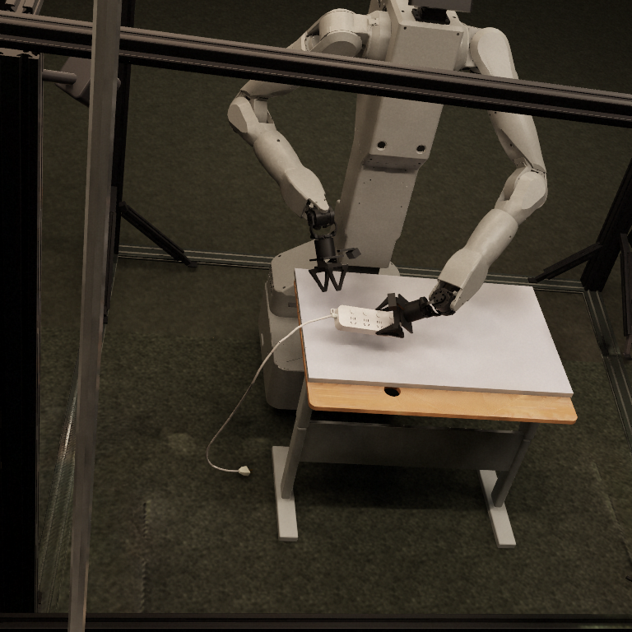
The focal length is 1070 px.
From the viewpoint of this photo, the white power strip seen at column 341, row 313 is 3.07 m away.
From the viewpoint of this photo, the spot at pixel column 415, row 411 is 3.02 m away.
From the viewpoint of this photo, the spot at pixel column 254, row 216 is 4.69 m away.
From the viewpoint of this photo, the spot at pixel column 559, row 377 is 3.22 m away.
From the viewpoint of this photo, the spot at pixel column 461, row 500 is 3.64 m away.
